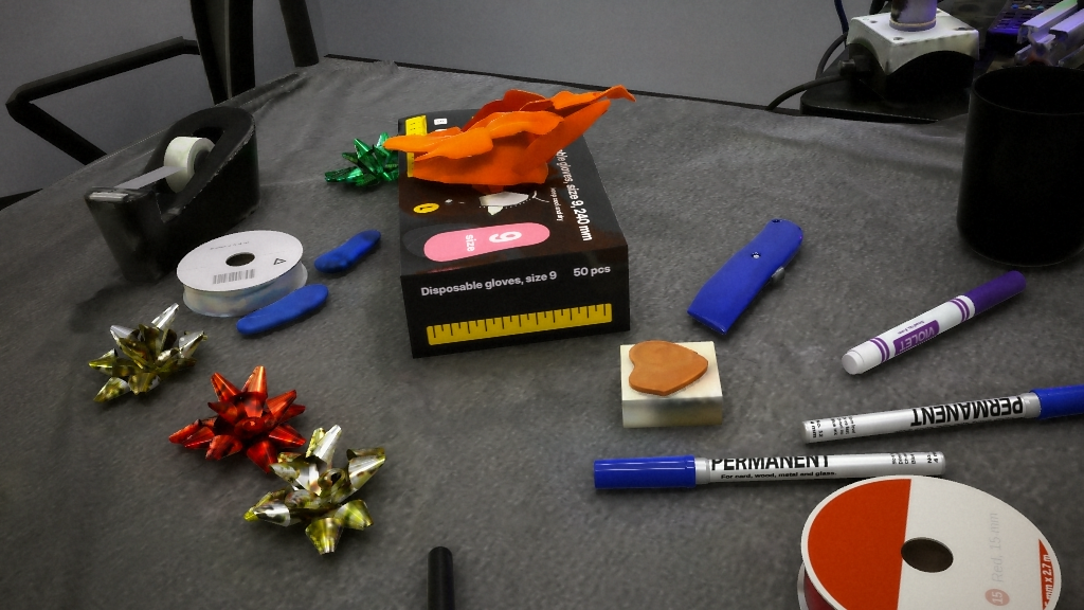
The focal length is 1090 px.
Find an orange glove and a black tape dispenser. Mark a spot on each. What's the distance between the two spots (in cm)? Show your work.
Orange glove: pixel (470, 156), depth: about 66.8 cm
Black tape dispenser: pixel (214, 175), depth: about 77.3 cm
Offset in the image plane: about 18.8 cm
Depth offset = 77.3 - 66.8 = 10.5 cm
Distance = sqrt(offset in the image plane^2 + depth offset^2) = sqrt(18.8^2 + 10.5^2) = 21.5 cm
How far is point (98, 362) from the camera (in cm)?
62.8
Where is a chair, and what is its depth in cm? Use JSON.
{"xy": [221, 51], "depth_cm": 148.8}
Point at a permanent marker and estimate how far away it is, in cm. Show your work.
Pixel: (799, 469)
Edge pixels: (695, 470), (945, 464)
Apparent size = sqrt((945 - 695)^2 + (470 - 464)^2) = 250 px
True size: about 11.6 cm
Distance = focal length * true size / apparent size = 1090 * 11.6 / 250 = 50.6 cm
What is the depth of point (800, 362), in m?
0.609
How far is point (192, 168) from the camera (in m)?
0.779
